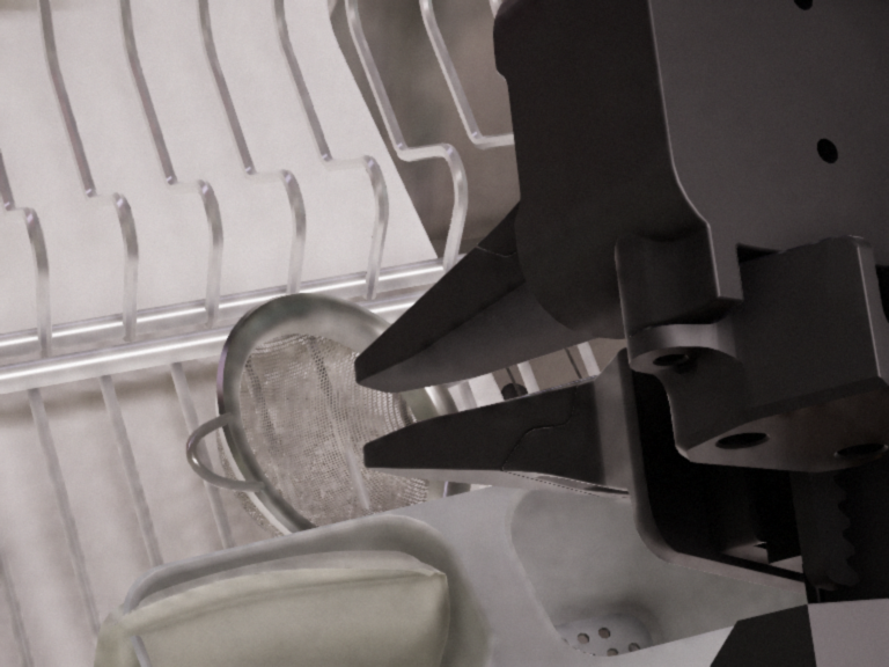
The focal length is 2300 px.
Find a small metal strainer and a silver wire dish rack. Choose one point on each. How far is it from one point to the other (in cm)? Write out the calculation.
Small metal strainer: pixel (241, 344), depth ≈ 58.5 cm
Silver wire dish rack: pixel (409, 273), depth ≈ 65.8 cm
Gap across the image ≈ 4.6 cm
Depth gap = 65.8 − 58.5 = 7.3 cm
Distance = √(gap across the image² + depth gap²) = √(4.6² + 7.3²) = 8.6 cm
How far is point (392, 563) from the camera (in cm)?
49.2
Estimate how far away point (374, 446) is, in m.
0.378
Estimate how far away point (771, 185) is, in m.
0.262
